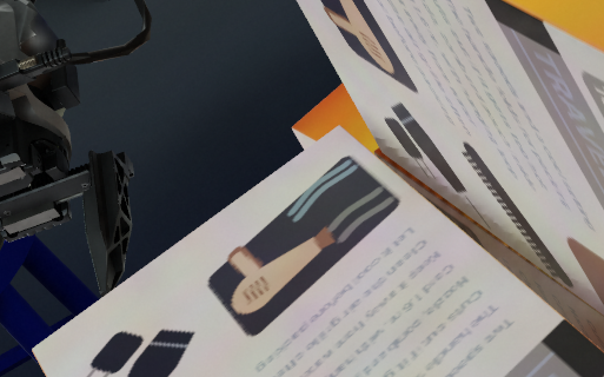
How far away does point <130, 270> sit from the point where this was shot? I'd estimate 255.6 centimetres.
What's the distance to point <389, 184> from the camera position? Approximately 46.4 centimetres.
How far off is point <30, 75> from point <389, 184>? approx 37.9 centimetres
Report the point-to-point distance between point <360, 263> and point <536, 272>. 4.6 centimetres or so.
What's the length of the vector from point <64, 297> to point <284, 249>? Around 167.9 centimetres.
